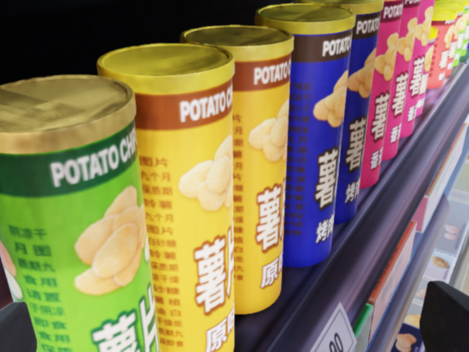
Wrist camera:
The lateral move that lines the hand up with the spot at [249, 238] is 2 centimeters right.
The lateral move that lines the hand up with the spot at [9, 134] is 8 centimeters left.
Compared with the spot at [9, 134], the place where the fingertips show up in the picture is lower.
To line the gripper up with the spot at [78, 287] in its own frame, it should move 6 centimeters left and 6 centimeters down.
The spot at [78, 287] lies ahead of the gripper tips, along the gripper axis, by 8 centimeters.
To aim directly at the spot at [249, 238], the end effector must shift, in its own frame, down.
